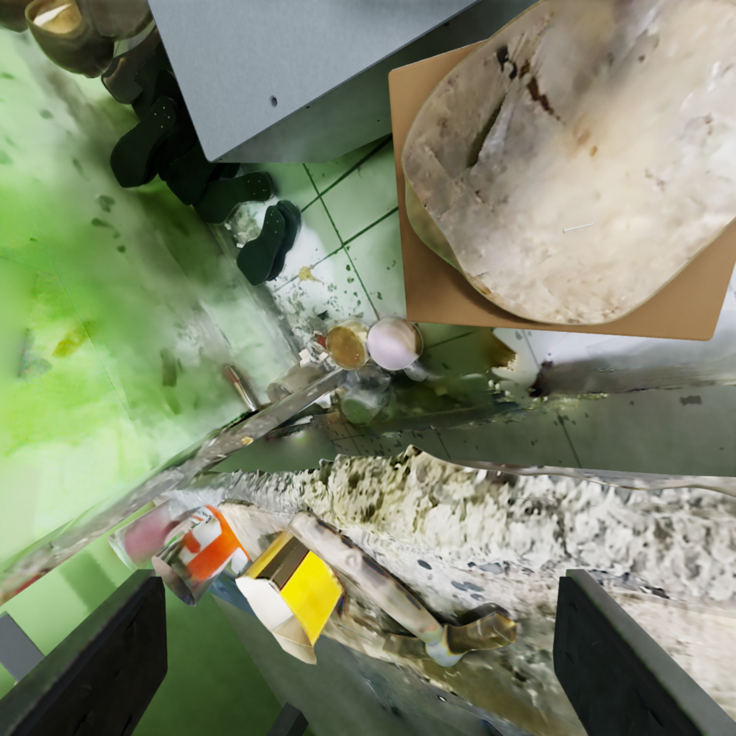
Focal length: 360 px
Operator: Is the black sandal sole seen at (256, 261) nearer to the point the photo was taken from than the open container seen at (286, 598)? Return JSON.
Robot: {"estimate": false}
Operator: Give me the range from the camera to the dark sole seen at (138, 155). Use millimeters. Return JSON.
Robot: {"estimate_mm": 814}
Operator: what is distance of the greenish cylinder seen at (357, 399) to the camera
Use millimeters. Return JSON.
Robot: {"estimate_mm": 893}
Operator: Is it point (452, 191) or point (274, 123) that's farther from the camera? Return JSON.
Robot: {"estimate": "point (274, 123)"}
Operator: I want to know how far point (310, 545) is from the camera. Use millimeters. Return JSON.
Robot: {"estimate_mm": 308}
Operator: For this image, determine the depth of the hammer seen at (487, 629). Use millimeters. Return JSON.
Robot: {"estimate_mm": 254}
